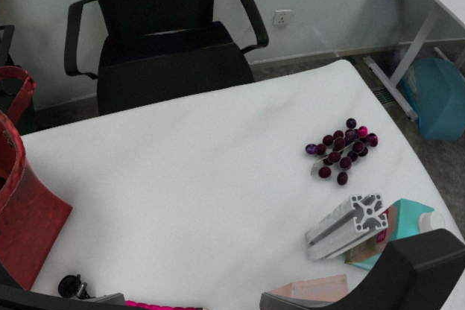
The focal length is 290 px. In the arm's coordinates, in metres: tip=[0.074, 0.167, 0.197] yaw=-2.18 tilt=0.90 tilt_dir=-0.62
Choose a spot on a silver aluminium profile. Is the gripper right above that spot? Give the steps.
Silver aluminium profile: at (361, 221)
Spot straight below the gripper: (193, 304)
Offset right in the image: about 0.158 m
Offset up in the image: about 0.058 m
Image right, in the arm's axes = (cos(yaw), sin(yaw)) = (cos(-2.18), sin(-2.18)) = (-0.572, -0.820)
Image up, in the arm's axes = (-sin(yaw), cos(yaw)) = (0.820, -0.572)
Move = offset right * image right + offset up * image up = 0.158 * (-0.572, -0.820) + 0.058 * (0.820, -0.572) = (-0.043, -0.163) m
Goal = tip + move = (0.074, 0.167) + (-0.043, -0.163) = (0.031, 0.004) m
Length of the move = sqrt((-0.043)^2 + (-0.163)^2) = 0.169 m
Lined up (within 0.02 m)? 0.169 >= 0.02, so no
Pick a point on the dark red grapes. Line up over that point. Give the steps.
Dark red grapes: at (343, 164)
Spot straight below the gripper: (193, 304)
Offset right in the image: about 0.217 m
Offset up in the image: about 0.171 m
Image right, in the arm's axes = (cos(yaw), sin(yaw)) = (cos(-2.18), sin(-2.18)) = (-0.572, -0.820)
Image up, in the arm's axes = (-sin(yaw), cos(yaw)) = (0.820, -0.572)
Move = offset right * image right + offset up * image up = 0.217 * (-0.572, -0.820) + 0.171 * (0.820, -0.572) = (0.016, -0.276) m
Goal = tip + move = (0.074, 0.167) + (0.016, -0.276) = (0.090, -0.109) m
Length of the move = sqrt(0.016^2 + (-0.276)^2) = 0.276 m
Lined up before moving (within 0.02 m)? 0.276 >= 0.02, so no
